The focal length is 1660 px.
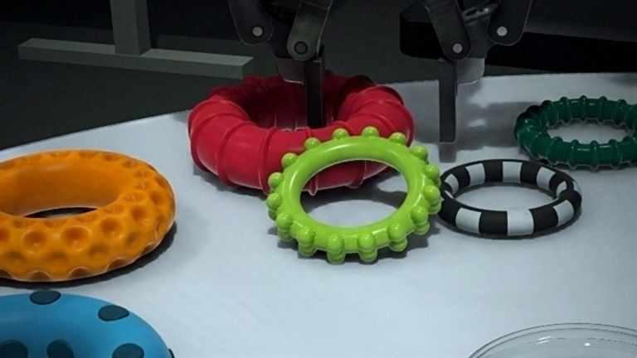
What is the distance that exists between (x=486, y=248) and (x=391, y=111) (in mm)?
93

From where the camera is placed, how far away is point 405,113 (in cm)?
70.1

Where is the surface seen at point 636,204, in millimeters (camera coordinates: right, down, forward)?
(127, 10, 659)

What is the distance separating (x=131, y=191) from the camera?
0.632 meters

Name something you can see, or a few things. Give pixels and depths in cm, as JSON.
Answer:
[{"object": "orange ring", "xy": [58, 255], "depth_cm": 60.3}, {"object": "dark green ring", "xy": [531, 119], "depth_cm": 71.4}]

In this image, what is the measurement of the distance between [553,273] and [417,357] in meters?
0.079

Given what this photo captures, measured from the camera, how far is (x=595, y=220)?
0.647m

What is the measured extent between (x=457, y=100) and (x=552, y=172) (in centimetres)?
11.5

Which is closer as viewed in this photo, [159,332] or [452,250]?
[159,332]

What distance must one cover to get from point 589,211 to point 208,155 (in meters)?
0.157

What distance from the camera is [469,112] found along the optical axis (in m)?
0.758

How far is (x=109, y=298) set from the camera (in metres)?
0.601

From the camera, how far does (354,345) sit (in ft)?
1.846

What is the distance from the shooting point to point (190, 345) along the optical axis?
0.567 meters

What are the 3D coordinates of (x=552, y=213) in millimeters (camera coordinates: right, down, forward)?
(90, 13, 634)

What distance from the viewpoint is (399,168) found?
0.646 m

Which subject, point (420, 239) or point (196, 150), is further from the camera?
point (196, 150)

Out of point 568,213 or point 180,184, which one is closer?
point 568,213
